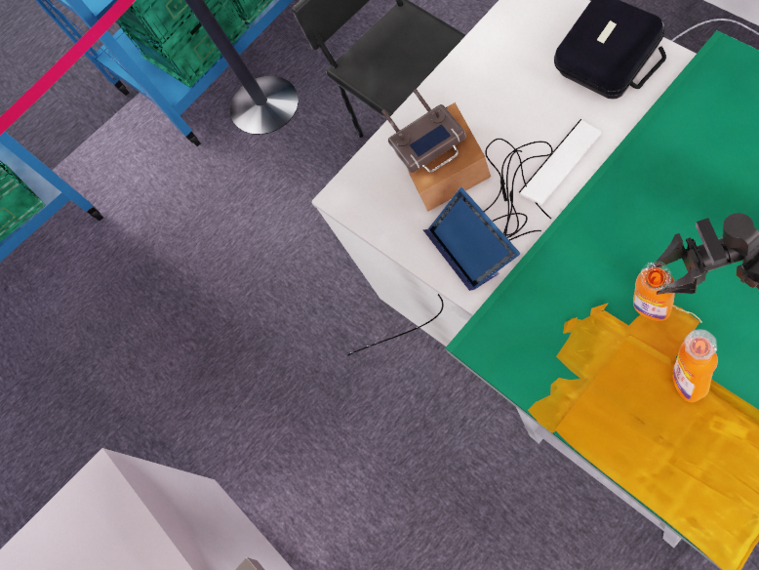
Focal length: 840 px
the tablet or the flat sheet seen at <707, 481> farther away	The tablet.
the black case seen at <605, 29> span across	0.27 m.
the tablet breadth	0.23 m.
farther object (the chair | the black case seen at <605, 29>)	The chair.
